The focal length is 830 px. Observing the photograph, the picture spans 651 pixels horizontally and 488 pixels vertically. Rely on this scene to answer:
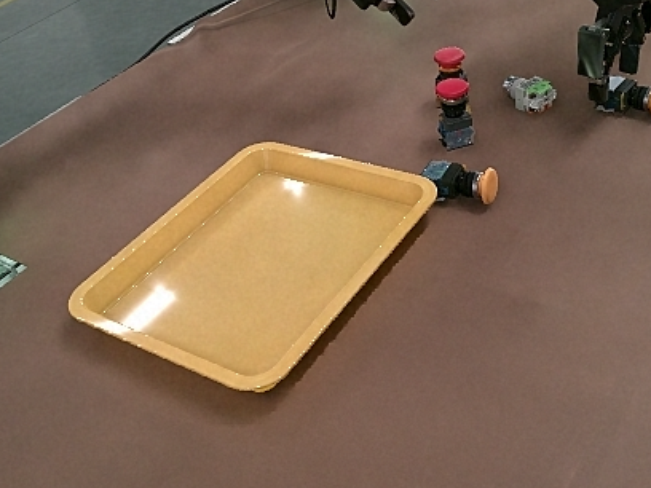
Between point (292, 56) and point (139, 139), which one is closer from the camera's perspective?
point (139, 139)

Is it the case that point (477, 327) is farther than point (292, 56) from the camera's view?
No

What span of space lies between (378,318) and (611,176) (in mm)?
321

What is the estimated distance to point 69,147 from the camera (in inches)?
44.93

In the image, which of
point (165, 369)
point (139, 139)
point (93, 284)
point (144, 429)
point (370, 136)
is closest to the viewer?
point (144, 429)

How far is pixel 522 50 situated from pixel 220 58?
1.515 ft

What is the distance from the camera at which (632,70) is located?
3.326 feet

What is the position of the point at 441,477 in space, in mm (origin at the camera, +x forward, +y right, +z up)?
(639, 88, -178)

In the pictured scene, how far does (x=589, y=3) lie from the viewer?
1248 millimetres

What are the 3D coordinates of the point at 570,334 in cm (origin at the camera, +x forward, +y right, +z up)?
(73.3, 21.5, -7.9)

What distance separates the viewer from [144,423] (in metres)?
0.727

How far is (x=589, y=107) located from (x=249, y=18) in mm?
635

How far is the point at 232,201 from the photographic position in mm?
970

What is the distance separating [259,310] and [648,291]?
365 millimetres

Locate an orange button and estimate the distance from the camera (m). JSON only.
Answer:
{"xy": [618, 94], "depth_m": 0.982}

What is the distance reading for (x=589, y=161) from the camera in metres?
0.930

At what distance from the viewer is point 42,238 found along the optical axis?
97.6cm

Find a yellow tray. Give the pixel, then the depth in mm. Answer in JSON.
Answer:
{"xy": [251, 281], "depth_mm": 851}

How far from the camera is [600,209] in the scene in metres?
0.861
